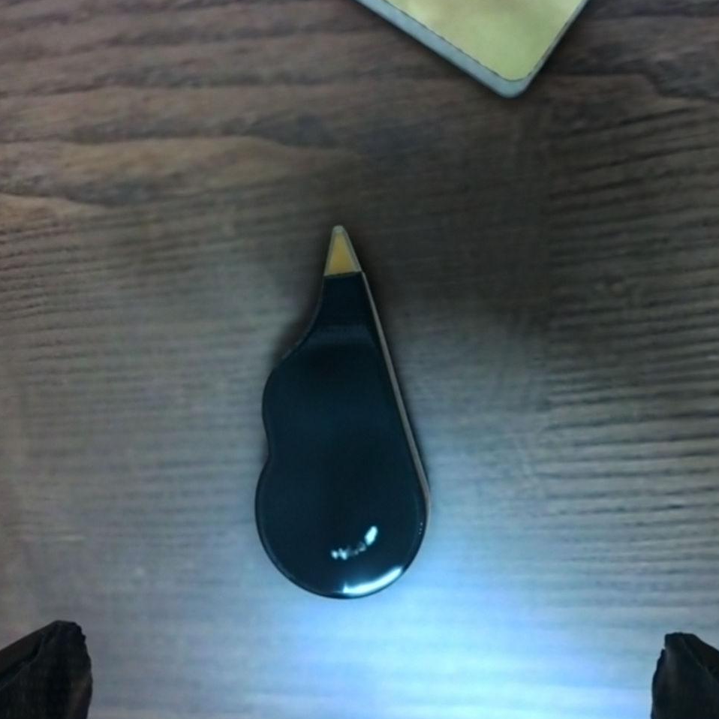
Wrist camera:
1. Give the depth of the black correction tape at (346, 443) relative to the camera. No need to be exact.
The depth is 17 cm.
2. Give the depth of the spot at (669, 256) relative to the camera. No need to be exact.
The depth is 17 cm.
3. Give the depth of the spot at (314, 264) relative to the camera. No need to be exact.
The depth is 18 cm.
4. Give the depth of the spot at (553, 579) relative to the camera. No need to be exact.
The depth is 17 cm.
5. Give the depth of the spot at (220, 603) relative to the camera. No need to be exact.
The depth is 19 cm.
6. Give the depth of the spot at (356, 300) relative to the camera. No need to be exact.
The depth is 17 cm.
